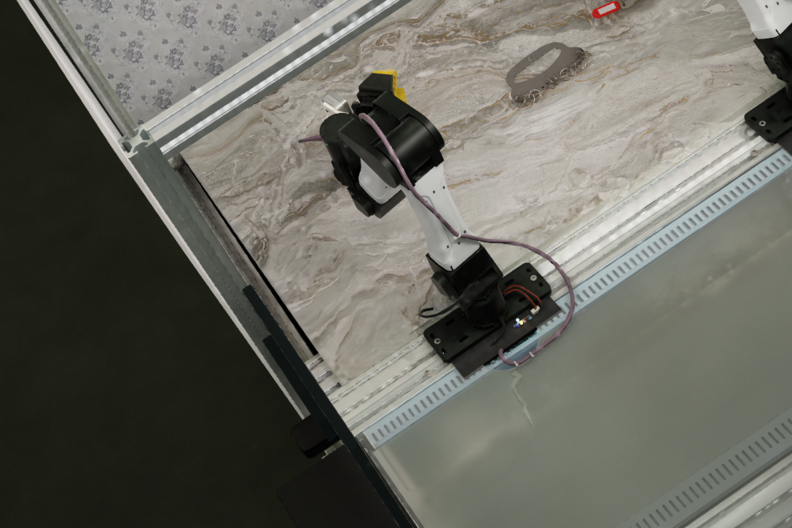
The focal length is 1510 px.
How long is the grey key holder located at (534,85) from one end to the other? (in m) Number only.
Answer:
0.14
